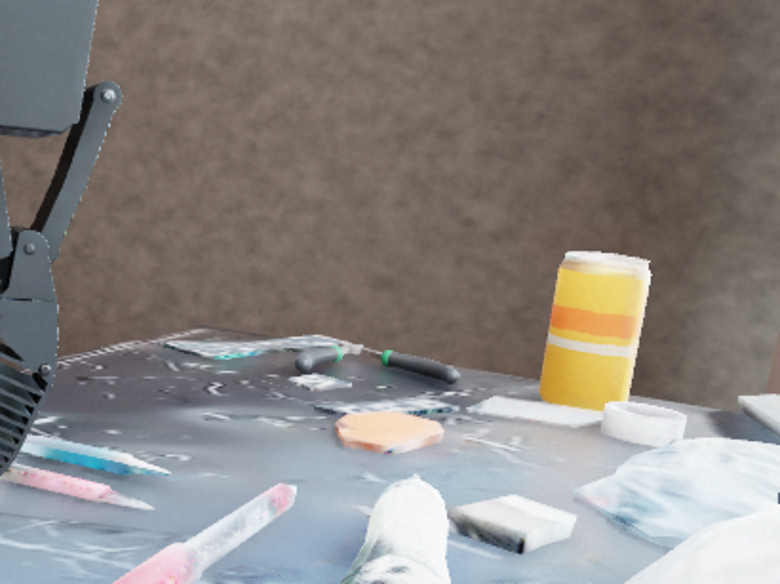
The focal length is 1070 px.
the yellow can broader than 3.6 cm
Answer in JSON.
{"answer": true}
